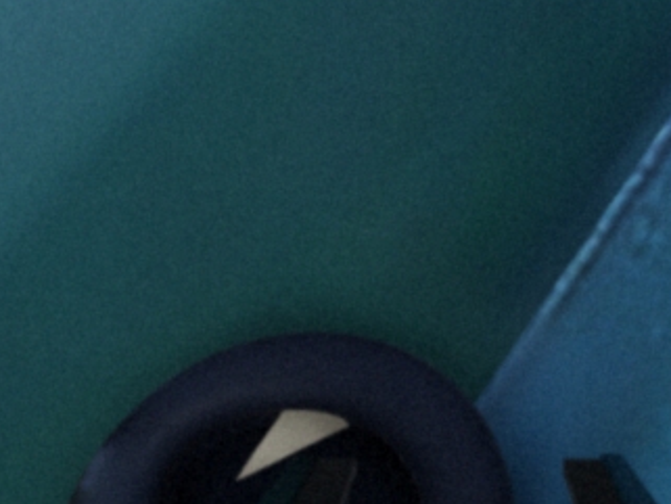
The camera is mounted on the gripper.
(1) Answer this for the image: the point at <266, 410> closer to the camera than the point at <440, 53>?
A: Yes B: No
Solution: A
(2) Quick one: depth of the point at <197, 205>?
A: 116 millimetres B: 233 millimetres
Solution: B
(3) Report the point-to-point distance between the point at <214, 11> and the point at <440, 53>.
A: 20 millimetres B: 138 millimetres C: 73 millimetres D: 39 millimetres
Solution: C
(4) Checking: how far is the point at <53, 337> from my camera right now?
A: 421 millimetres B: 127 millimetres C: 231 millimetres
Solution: C
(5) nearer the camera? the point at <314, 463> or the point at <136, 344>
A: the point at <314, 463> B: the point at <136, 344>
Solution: A
